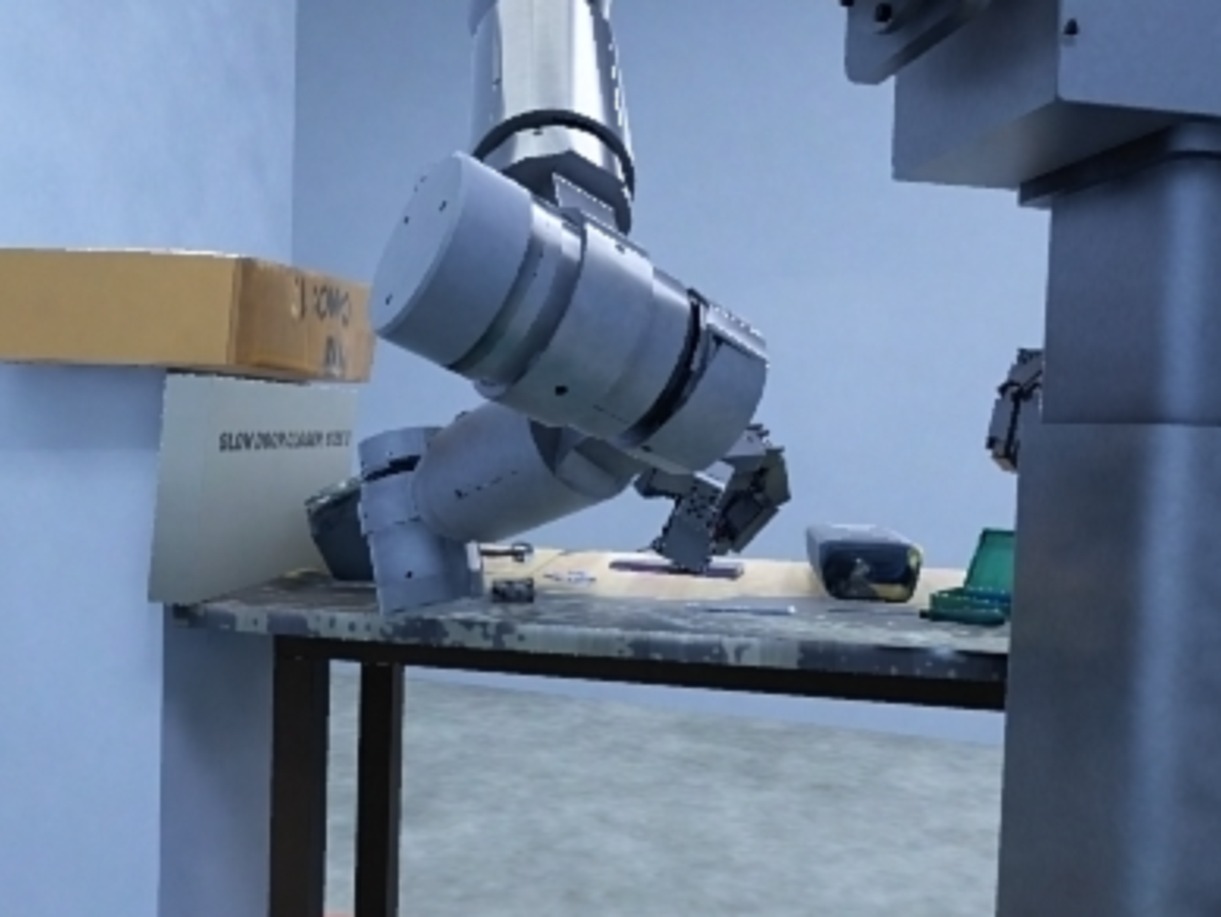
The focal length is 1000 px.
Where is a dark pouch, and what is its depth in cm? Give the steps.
Position in the image: (858, 576)
Edges: (810, 563), (922, 563)
Size in the image = 922 − 810 = 112 px
Real size ≈ 10.7 cm
Distance = focal length × real size / size in the image = 1000 × 10.7 / 112 = 95.5 cm
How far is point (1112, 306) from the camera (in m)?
0.590
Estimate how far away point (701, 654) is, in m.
0.762
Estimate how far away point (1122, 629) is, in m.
0.563
